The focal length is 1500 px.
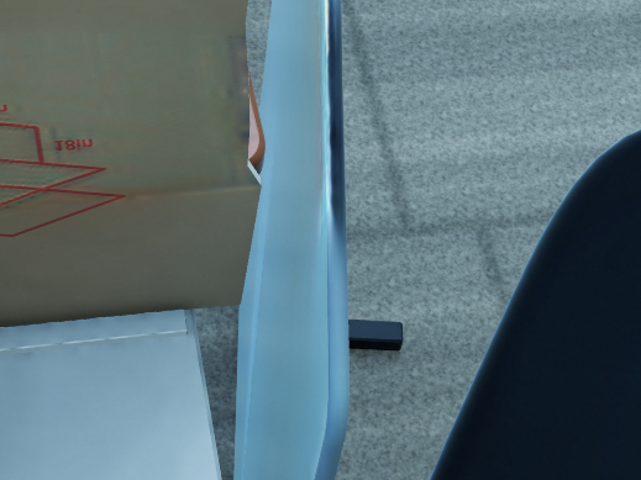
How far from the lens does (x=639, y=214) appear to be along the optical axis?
0.91 metres

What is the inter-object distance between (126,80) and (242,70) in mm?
43

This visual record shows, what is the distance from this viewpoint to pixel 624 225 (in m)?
0.91

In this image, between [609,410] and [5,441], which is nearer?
[5,441]

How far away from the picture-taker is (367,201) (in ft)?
5.21

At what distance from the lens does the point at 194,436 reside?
2.244ft

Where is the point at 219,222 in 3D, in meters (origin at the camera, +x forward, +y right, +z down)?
(0.652, -0.044, -0.008)

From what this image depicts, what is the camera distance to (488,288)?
5.055 ft

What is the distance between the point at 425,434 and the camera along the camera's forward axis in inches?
56.46

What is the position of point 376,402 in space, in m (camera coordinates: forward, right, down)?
(1.449, 0.054, 0.157)

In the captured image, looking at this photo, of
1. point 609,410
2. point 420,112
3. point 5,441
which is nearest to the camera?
point 5,441

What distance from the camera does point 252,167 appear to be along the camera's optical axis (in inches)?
24.56

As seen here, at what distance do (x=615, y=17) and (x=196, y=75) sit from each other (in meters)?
1.31

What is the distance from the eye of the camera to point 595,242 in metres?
0.90

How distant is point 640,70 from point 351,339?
1.739 feet

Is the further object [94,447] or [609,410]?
[609,410]

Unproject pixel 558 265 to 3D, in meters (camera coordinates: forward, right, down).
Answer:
(0.884, 0.141, 0.015)

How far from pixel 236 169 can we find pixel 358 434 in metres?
0.84

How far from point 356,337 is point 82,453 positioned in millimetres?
805

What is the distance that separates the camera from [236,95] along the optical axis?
0.57 meters

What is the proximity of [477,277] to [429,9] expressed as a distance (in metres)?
0.38

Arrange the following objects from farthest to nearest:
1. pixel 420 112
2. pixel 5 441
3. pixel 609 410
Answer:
1. pixel 420 112
2. pixel 609 410
3. pixel 5 441
